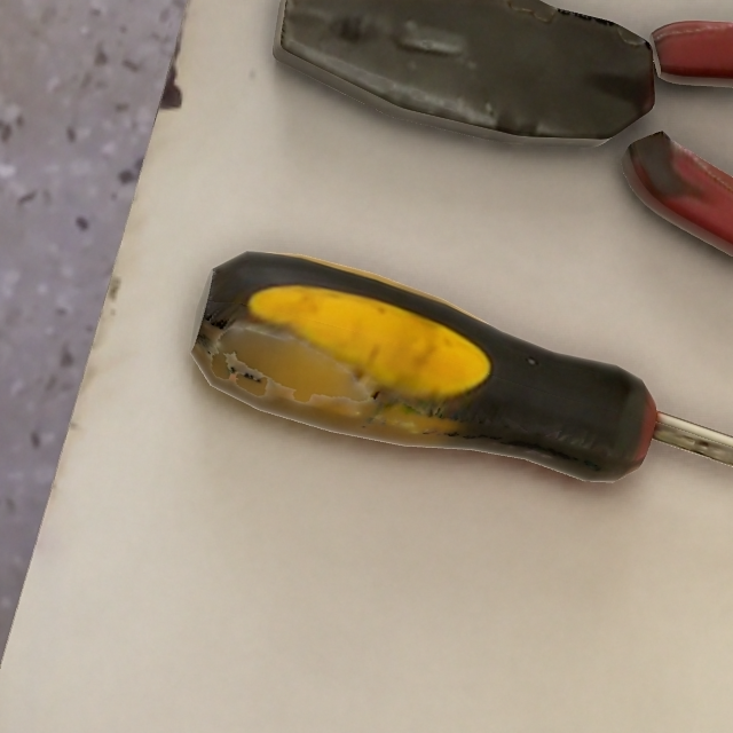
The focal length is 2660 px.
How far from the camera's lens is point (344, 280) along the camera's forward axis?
543 millimetres

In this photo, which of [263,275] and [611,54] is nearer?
[263,275]

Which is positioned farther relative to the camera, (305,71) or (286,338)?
(305,71)

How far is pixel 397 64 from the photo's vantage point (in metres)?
0.566

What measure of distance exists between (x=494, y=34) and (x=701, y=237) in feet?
0.207

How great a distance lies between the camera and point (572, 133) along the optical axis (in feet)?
1.875

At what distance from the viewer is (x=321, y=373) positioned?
0.537 metres

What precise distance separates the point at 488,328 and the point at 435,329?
1.4 centimetres

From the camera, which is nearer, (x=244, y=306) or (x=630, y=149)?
(x=244, y=306)

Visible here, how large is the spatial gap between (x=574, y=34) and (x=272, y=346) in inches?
3.96

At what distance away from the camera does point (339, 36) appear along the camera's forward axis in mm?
564

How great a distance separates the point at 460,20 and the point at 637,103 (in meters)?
0.043

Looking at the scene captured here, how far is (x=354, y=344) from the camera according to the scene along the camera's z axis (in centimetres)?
53.7

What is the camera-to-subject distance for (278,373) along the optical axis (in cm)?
53.8

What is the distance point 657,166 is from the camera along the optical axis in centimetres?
57.1

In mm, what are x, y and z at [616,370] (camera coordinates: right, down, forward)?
(52, 1, 556)

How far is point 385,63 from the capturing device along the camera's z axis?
22.25 inches

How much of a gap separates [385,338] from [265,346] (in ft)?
0.080

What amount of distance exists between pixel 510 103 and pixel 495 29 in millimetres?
16

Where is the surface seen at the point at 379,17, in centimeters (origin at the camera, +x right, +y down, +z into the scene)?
(0.3, -7.4, 56.6)

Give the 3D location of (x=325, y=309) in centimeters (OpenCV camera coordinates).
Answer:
(-0.8, -1.1, 53.7)
